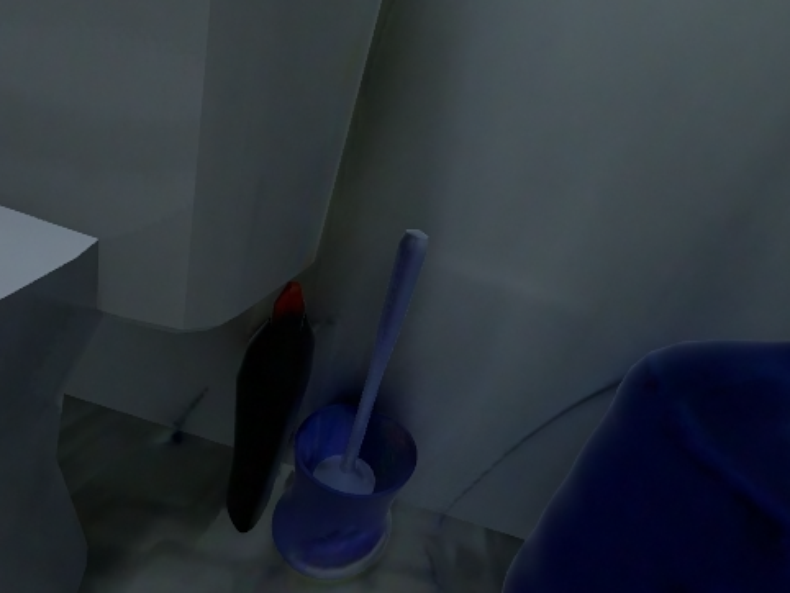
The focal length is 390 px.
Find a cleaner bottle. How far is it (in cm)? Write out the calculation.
Pixel: (286, 359)
Edges: (234, 411), (293, 430)
Apparent span = sqrt((293 - 234)^2 + (430 - 411)^2) = 62 px
Actual span ≈ 6.2 cm
Depth = focal length * actual span / apparent span = 390 * 6.2 / 62 = 39.0 cm
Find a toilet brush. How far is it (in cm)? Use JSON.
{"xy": [400, 287], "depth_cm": 34.5}
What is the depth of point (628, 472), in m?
0.307
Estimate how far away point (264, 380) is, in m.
0.382
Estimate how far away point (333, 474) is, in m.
0.442
